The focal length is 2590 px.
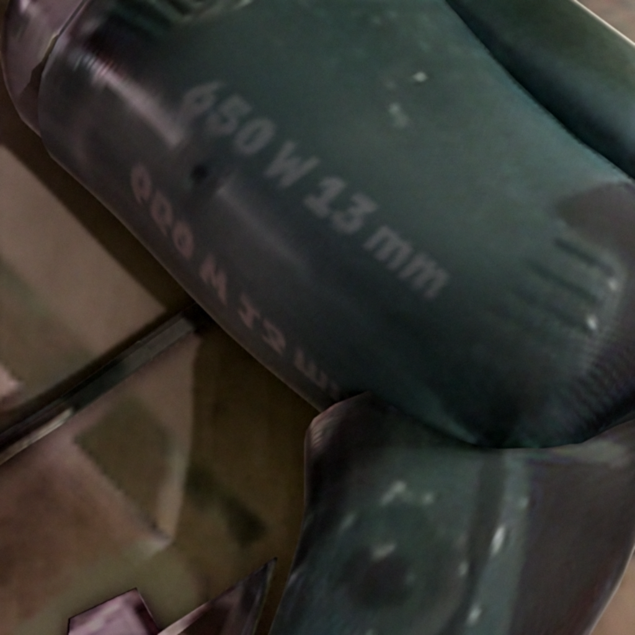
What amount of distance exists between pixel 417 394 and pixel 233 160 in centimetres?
7.3

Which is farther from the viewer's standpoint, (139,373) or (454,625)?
(139,373)

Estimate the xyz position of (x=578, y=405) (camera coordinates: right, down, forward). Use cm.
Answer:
(6.1, 2.0, 60.2)

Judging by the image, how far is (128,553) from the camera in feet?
2.146

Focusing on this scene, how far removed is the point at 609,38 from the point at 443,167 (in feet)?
0.189

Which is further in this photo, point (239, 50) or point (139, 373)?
point (139, 373)

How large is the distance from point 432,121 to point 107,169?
0.280 ft

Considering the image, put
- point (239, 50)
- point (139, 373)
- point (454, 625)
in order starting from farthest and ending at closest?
point (139, 373) → point (239, 50) → point (454, 625)

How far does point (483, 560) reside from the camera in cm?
59.2

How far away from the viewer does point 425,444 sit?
60.3 cm

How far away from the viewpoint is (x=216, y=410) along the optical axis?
2.217ft

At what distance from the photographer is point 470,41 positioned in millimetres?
637

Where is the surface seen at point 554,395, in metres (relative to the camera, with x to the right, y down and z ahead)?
(0.055, 0.018, 0.599)

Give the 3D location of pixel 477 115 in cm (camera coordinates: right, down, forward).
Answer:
(3.9, -4.9, 62.4)

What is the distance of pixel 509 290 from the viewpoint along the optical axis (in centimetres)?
60.2

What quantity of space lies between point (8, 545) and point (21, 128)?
127 millimetres

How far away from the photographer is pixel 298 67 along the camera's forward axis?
2.052 feet

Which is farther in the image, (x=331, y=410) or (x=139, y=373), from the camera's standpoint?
(x=139, y=373)

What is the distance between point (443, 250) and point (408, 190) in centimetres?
1.8

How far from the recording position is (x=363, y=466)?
60.3 cm

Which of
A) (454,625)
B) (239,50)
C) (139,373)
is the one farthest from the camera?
(139,373)

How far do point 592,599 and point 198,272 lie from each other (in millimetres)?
127

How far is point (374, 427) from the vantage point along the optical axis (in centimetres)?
60.7
